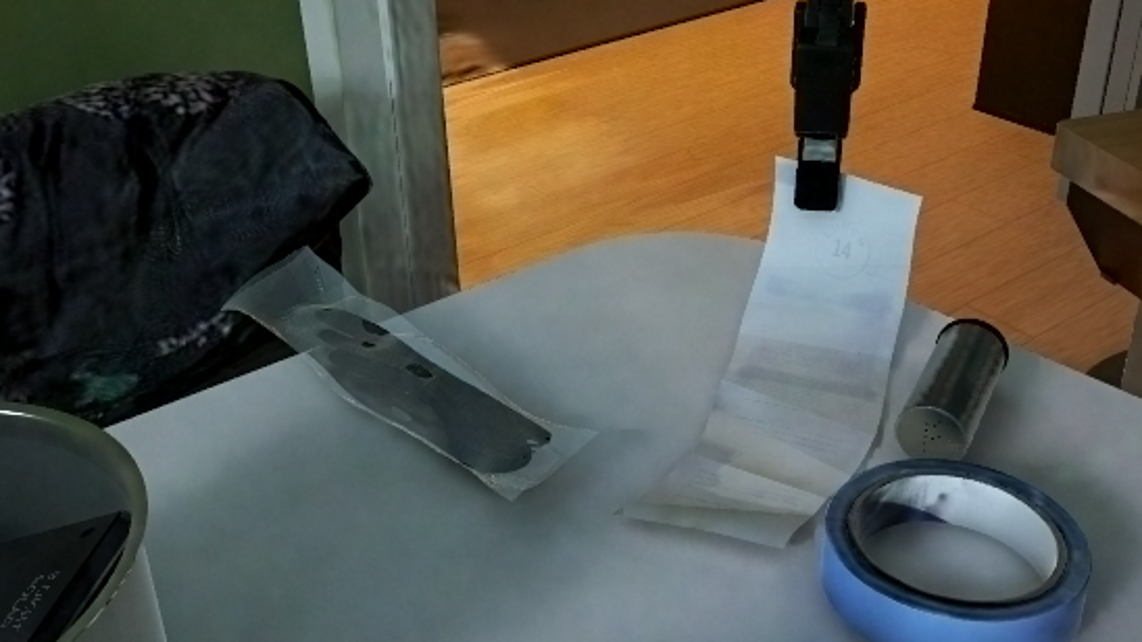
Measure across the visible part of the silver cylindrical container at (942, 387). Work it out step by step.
Physical size ≈ 3.1 cm
Edge pixels: (919, 377), (985, 407)
Apparent size = sqrt((985 - 919)^2 + (407 - 377)^2) = 72 px
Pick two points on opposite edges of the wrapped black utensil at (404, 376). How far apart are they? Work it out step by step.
Physical size ≈ 4.6 cm
Edge pixels: (379, 417), (429, 339)
Apparent size = sqrt((429 - 379)^2 + (417 - 339)^2) = 93 px
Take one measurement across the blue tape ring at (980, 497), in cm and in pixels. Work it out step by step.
Physical size ≈ 9.2 cm
Edge pixels: (823, 539), (1085, 591)
Apparent size = sqrt((1085 - 823)^2 + (591 - 539)^2) = 267 px
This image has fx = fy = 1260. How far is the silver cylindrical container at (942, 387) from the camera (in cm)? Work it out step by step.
Distance from the camera = focal length * physical size / apparent size = 1260 * 3.1 / 72 = 54.2 cm
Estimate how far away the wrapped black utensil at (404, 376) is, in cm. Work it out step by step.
Distance from the camera = focal length * physical size / apparent size = 1260 * 4.6 / 93 = 62.3 cm
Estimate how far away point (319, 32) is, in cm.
119.6
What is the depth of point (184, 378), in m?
1.026
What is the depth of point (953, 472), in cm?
51.1
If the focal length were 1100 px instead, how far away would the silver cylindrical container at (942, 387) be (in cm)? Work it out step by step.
Distance from the camera = focal length * physical size / apparent size = 1100 * 3.1 / 72 = 47.4 cm
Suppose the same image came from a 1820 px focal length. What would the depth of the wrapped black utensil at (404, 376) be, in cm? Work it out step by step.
Distance from the camera = focal length * physical size / apparent size = 1820 * 4.6 / 93 = 90.0 cm
